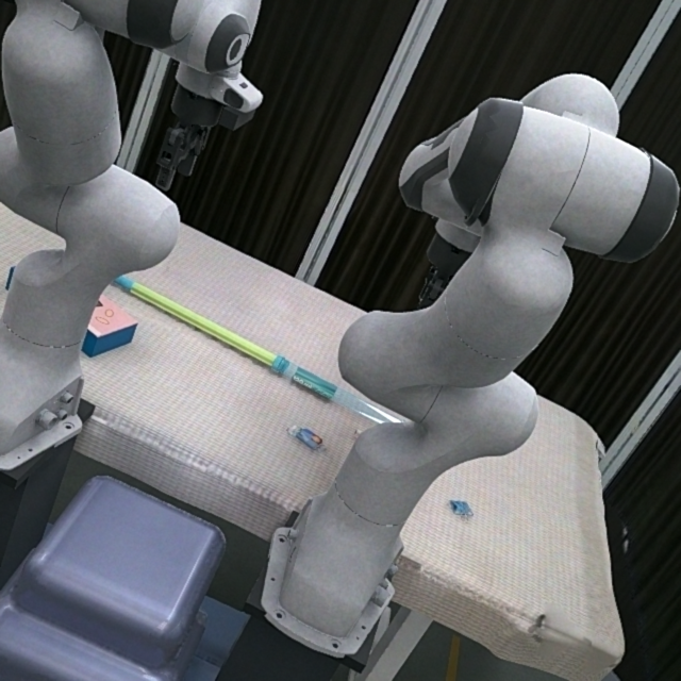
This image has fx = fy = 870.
farther target (point 643,314, point 203,466) = Point 643,314.
point 75,32 z distance from camera = 0.82 m.
lens-to-point 282,151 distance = 2.26 m.
distance from point 282,151 to point 651,270 = 0.99 m.
dist point 581,285 to point 203,466 = 1.37 m.
point 581,285 depth (from camera) = 2.33 m.
